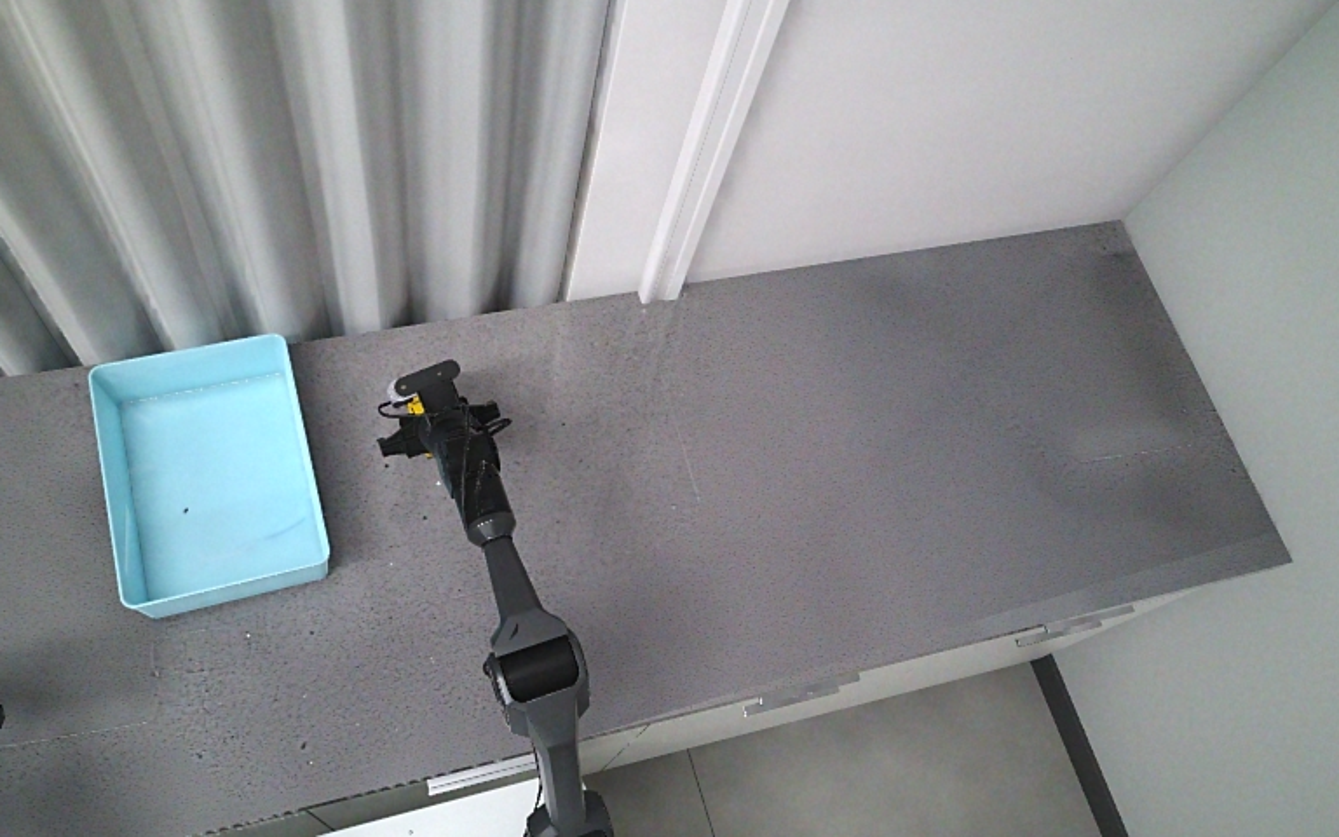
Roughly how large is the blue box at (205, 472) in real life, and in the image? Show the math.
True span ≈ 32.9 cm
Opposite edges: (183, 349), (229, 601)
Span in the image = sqrt((229 - 183)^2 + (601 - 349)^2) = 256 px
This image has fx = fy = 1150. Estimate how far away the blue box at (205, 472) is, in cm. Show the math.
Depth = focal length * true span / span in the image = 1150 * 32.9 / 256 = 147.8 cm
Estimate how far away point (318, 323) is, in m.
1.647
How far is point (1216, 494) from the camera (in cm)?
177.0
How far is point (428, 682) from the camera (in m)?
1.457
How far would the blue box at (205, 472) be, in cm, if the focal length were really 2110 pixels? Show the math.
Depth = focal length * true span / span in the image = 2110 * 32.9 / 256 = 271.2 cm
